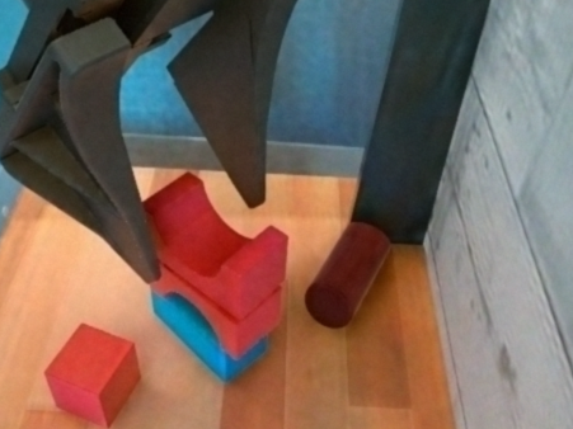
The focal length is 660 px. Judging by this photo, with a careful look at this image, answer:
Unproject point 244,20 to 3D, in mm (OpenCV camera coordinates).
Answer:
(-16, -75, 252)

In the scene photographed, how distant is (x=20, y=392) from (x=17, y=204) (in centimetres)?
13.2

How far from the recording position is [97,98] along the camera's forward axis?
0.653 feet

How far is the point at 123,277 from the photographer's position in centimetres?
36.3

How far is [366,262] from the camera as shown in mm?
345

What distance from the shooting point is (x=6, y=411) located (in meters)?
0.304

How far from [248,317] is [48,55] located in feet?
0.468

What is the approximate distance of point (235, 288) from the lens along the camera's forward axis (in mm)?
263

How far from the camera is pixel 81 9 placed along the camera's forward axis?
193 mm

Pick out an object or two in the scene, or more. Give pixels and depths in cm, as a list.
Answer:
- dark red cylinder (365, 260): 34.5 cm
- red block (208, 263): 28.3 cm
- red arch (228, 331): 28.4 cm
- red cube (93, 373): 28.6 cm

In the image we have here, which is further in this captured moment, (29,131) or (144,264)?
(144,264)

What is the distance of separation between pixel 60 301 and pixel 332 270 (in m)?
0.145

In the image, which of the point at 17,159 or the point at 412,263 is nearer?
the point at 17,159

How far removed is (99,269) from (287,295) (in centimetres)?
10.6

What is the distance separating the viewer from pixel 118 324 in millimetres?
341

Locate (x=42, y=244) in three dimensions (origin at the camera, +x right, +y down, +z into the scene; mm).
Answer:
(-140, 17, 377)

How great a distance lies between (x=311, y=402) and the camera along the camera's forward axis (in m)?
0.314

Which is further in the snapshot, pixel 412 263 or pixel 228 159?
pixel 412 263
